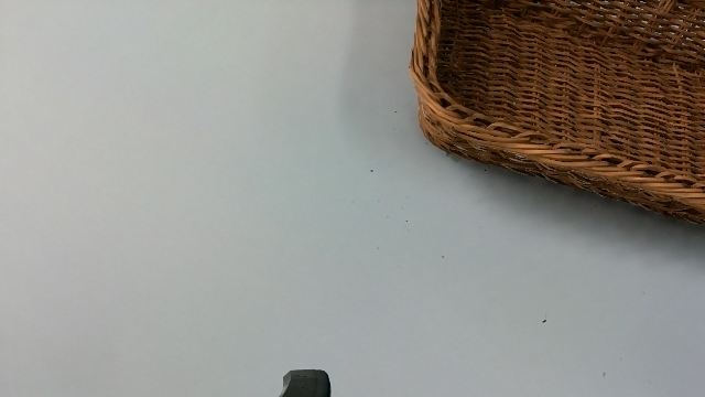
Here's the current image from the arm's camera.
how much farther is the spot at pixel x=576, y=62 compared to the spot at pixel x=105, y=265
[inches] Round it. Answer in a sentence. From the viewpoint, the spot at pixel x=576, y=62 is farther than the spot at pixel x=105, y=265 by approximately 6in.
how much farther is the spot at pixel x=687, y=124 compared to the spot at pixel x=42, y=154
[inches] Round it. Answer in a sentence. From the viewpoint, the spot at pixel x=687, y=124 is farther than the spot at pixel x=42, y=154 by approximately 6in.
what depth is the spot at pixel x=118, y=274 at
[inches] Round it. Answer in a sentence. The picture puts the spot at pixel x=118, y=274 at a depth of 16in.
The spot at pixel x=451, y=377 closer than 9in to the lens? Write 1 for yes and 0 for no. 0
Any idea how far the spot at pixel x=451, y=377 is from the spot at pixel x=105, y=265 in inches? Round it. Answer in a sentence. The straight-line distance between the spot at pixel x=451, y=377 and the spot at pixel x=105, y=265 is 8in.
